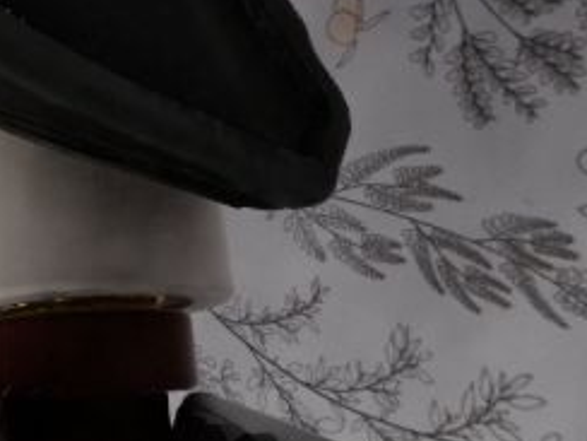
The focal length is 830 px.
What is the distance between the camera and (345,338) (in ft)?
0.79

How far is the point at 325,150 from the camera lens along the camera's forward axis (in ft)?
0.26

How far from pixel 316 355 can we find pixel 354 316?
18 mm

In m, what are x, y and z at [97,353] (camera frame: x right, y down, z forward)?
(-0.020, 0.014, 0.084)

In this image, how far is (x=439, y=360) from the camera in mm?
223

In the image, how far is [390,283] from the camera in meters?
0.23

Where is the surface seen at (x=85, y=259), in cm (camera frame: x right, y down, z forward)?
(-2.1, 0.4, 8.1)

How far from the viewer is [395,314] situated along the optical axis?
0.23 meters

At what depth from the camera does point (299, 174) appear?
0.245 feet

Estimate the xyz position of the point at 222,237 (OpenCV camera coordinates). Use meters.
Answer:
(-0.008, 0.002, 0.095)

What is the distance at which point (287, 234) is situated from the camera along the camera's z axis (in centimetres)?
24.9

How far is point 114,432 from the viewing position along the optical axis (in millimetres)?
88

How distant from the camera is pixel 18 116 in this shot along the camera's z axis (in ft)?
0.21

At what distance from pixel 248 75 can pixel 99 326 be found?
0.03 m
